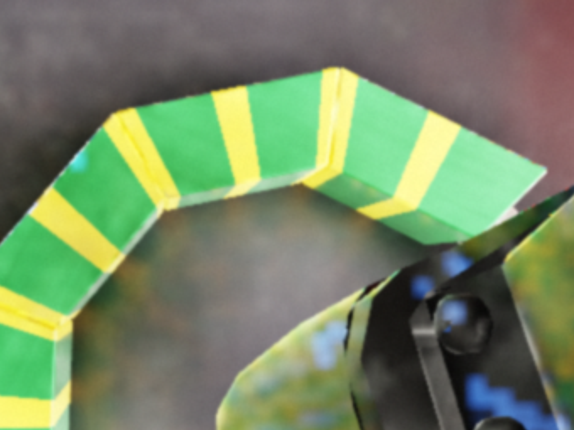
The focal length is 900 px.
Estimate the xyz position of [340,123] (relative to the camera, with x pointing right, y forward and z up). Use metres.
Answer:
(0.005, 0.080, 0.008)

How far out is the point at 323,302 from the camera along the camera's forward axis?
0.094 metres

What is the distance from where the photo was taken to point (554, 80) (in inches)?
3.92

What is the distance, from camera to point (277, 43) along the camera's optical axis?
9.5cm

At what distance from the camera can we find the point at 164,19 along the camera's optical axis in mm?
94

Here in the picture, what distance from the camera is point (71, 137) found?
0.300ft

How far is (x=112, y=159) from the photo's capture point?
7.7cm

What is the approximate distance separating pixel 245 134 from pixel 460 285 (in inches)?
1.18

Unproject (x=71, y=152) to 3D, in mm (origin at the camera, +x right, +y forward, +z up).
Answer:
(-22, 91, 6)

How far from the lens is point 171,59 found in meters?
0.094

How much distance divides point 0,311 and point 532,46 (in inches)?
2.44

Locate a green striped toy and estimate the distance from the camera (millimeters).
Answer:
[279, 129], 79 millimeters

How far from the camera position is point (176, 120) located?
0.255 ft

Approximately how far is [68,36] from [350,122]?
33mm
